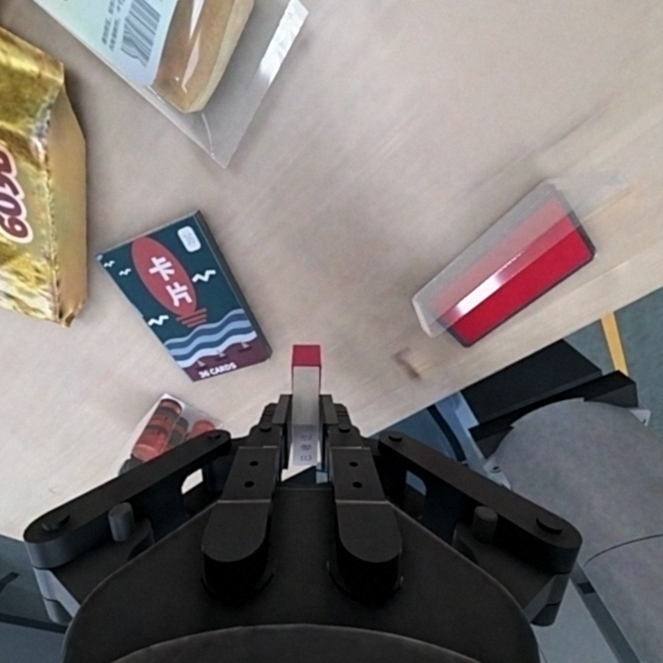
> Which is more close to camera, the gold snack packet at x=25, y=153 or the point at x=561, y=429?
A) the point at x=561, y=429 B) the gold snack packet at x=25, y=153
B) the gold snack packet at x=25, y=153
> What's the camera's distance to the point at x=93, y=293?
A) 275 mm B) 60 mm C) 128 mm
A) 275 mm
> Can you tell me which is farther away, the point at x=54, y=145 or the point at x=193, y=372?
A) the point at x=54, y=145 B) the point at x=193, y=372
B) the point at x=193, y=372
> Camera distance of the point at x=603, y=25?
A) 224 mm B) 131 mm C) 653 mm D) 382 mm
A) 224 mm
